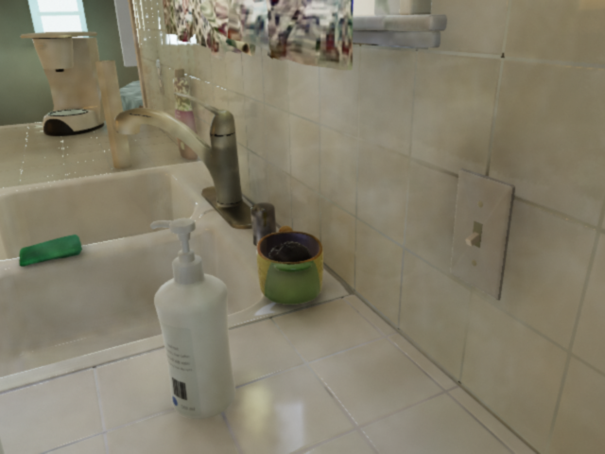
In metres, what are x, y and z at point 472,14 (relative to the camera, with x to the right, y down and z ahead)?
(0.146, -0.183, 0.424)

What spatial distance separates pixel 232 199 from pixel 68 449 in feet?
2.008

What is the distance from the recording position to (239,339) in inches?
24.57

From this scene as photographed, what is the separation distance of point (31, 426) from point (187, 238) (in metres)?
0.256

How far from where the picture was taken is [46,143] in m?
1.665

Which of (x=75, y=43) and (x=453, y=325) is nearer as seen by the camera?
(x=453, y=325)

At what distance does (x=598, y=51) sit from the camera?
331mm

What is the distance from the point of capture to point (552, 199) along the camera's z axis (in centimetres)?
38.6

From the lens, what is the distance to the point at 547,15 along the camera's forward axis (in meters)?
0.360

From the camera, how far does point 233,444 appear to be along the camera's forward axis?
0.470m

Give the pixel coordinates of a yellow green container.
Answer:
(280,282)

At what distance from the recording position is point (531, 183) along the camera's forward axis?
15.78 inches

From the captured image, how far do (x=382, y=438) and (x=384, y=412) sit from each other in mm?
34

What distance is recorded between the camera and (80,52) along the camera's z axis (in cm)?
177.6

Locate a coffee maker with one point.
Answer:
(77, 78)

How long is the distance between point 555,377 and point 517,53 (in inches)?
10.63

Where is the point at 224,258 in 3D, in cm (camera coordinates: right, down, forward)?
(-14.6, 5.9, 92.4)

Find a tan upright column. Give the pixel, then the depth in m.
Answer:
[124,161], 1.349 m

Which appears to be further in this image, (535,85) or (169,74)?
(169,74)
